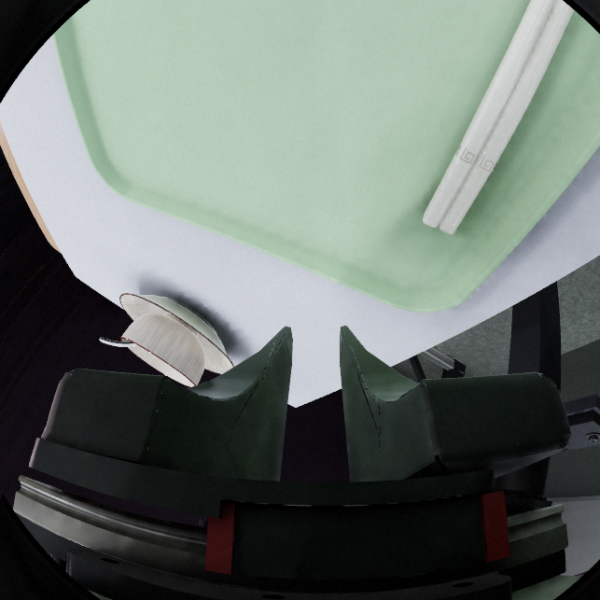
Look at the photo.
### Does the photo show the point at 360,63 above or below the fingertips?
Above

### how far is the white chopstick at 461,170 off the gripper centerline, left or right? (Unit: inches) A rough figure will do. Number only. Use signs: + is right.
+2

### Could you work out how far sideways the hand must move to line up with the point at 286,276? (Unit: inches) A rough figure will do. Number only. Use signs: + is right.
-1

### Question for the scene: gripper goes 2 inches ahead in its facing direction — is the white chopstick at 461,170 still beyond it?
No

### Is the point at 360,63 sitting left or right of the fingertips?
right

